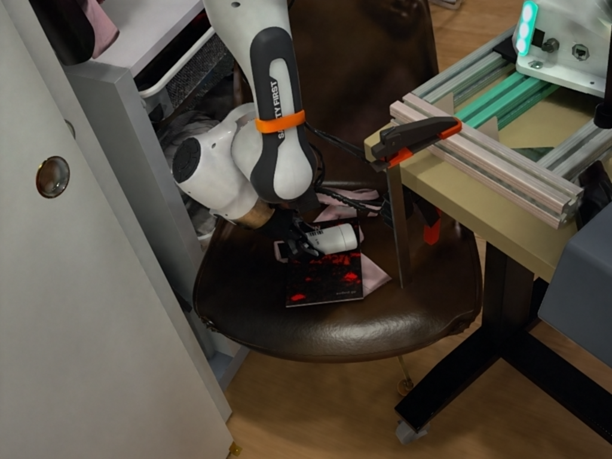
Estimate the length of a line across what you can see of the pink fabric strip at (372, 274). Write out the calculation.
Actual size ≈ 4.4 cm
Opposite edges: (362, 275), (386, 273)
Apparent size = √((386 − 362)² + (275 − 273)²) = 24 px
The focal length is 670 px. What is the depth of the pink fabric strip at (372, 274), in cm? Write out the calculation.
Depth = focal length × actual size ÷ apparent size = 670 × 4.4 ÷ 24 = 122.8 cm
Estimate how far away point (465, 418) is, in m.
1.52
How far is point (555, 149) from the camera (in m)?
0.78
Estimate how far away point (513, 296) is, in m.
1.37
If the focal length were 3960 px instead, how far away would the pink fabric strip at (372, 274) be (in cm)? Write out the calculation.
Depth = focal length × actual size ÷ apparent size = 3960 × 4.4 ÷ 24 = 726.0 cm
